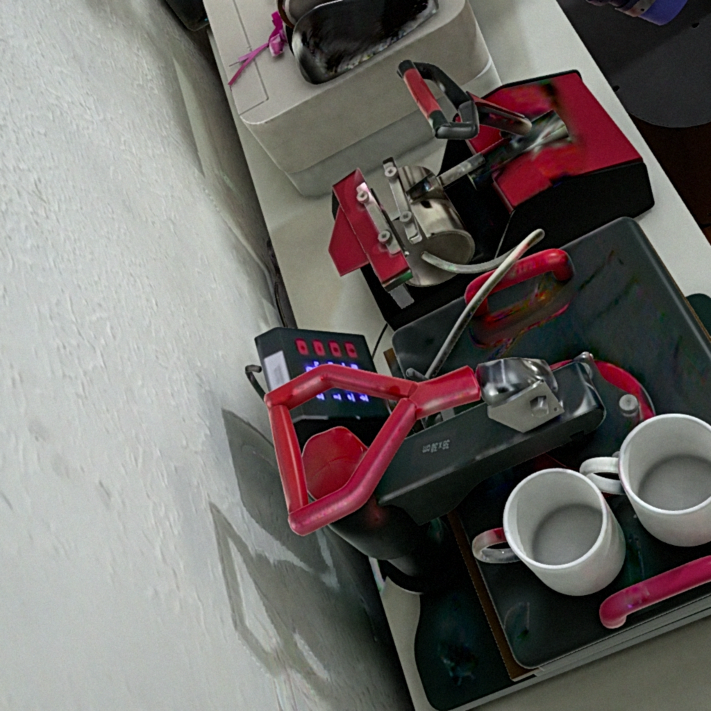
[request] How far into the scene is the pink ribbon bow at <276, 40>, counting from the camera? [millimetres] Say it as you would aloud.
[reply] one thousand two hundred thirty-five millimetres
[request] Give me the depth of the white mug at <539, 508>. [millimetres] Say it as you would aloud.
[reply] eight hundred thirty-three millimetres
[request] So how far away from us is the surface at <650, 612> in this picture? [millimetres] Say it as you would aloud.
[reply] seven hundred ninety-eight millimetres
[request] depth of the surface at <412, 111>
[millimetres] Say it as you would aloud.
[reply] one thousand two hundred sixty-four millimetres
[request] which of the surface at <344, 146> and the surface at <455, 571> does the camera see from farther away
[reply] the surface at <344, 146>
